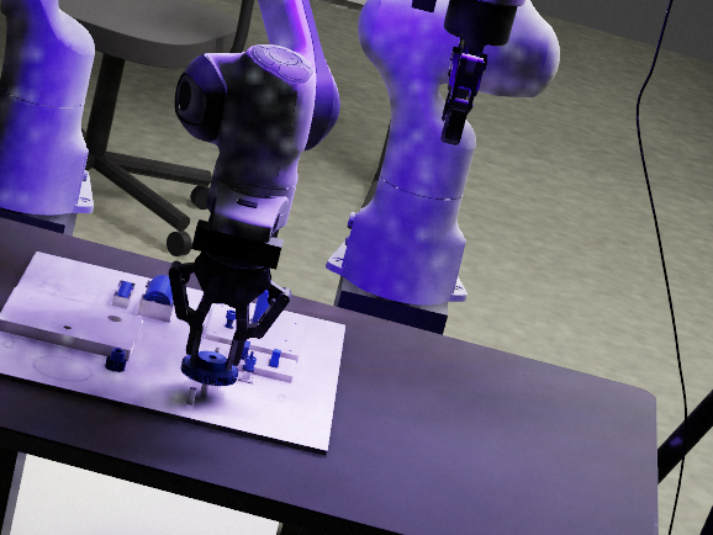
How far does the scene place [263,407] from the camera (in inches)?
98.69

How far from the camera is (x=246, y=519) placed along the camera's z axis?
3.45 m

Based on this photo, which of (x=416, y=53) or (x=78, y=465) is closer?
(x=78, y=465)

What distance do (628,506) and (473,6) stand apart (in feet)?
1.87

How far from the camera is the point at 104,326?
101.61 inches

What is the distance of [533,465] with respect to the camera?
255.1 cm

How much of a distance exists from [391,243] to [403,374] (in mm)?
270

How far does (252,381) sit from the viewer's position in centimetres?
256.3

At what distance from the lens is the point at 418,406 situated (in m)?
2.63

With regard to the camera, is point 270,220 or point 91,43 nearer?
point 270,220

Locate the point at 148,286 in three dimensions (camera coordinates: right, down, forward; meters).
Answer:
(-0.243, 0.022, 2.702)

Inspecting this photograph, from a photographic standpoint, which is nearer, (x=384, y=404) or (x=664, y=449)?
(x=384, y=404)

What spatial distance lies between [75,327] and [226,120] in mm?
327

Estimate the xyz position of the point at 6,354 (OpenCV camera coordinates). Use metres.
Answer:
(-0.375, 0.093, 2.477)

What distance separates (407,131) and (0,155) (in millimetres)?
516

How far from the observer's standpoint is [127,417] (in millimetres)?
2417

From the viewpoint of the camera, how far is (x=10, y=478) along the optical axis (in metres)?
3.04

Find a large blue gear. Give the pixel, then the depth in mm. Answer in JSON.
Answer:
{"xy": [206, 360], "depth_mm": 2478}
